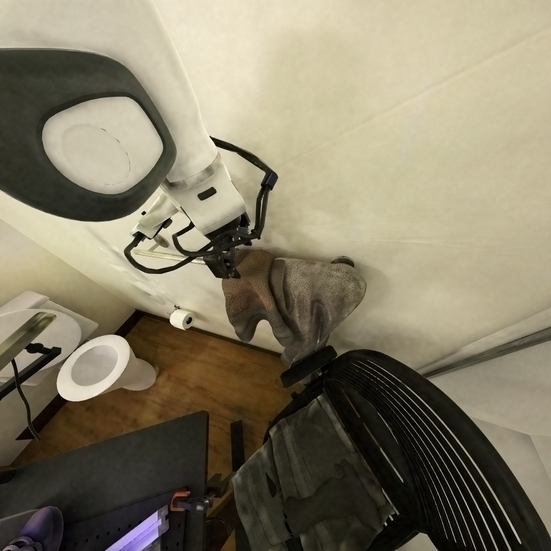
* **depth at the black chair @ 510,493:** 12.0 inches
* **farther target (the small towel @ 254,304, the toilet roll @ 181,316):** the toilet roll
* **measured depth of the large grey towel @ 335,520:** 21.2 inches
* **point-to-point distance the toilet roll @ 181,316–the small towel @ 254,304:** 31.8 inches
* **camera range to the spot at pixel 204,468:** 18.4 inches
* **range to the spot at pixel 21,335:** 17.1 inches
* **farther target (the spot at pixel 260,65, the spot at pixel 404,338):** the spot at pixel 404,338
* **distance from the spot at pixel 260,65 to the large grey towel @ 335,520:** 44.8 inches
